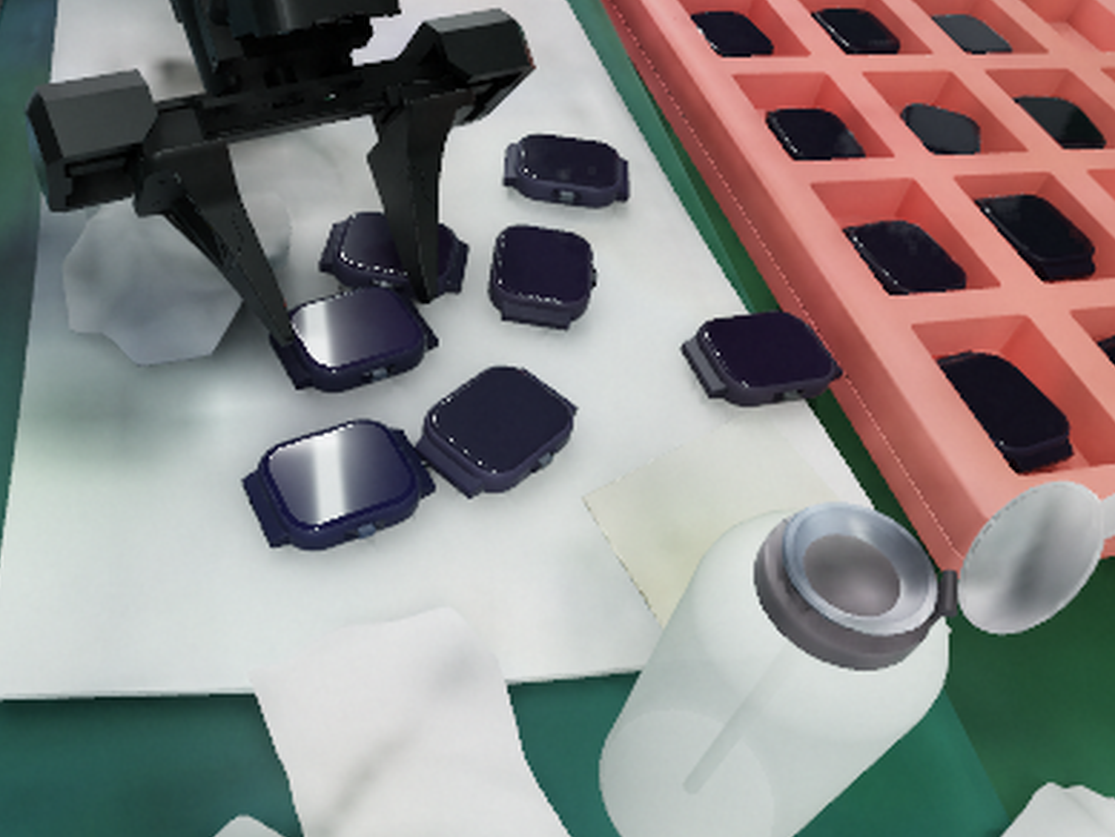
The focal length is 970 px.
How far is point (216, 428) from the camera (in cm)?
36.1
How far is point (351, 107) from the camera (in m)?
0.375
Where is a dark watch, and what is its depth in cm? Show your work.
Location: (560, 156)
Edge pixels: (505, 162), (630, 179)
Size in pixels = sqrt((630 - 505)**2 + (179 - 162)**2) = 126 px
Actual size ~ 6.1 cm
Distance = focal length * actual size / size in pixels = 970 * 6.1 / 126 = 47.0 cm
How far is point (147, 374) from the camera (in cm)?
37.5
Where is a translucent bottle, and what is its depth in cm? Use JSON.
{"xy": [749, 660], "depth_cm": 19.8}
